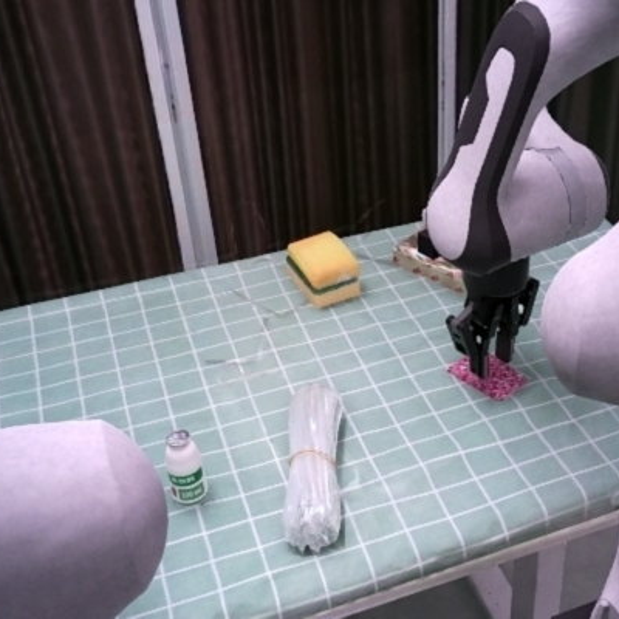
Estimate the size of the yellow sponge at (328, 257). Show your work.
True span ≈ 7.3 cm
Edge pixels: (298, 268), (349, 251)
Span in pixels = √((349 - 298)² + (268 - 251)²) = 54 px
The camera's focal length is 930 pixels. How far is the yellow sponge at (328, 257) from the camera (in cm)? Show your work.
Depth = focal length × true span / span in pixels = 930 × 7.3 / 54 = 125.7 cm
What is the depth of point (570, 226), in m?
0.863
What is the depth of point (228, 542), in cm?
92.3
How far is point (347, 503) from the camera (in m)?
0.956
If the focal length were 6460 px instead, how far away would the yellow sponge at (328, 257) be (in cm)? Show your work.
Depth = focal length × true span / span in pixels = 6460 × 7.3 / 54 = 873.3 cm
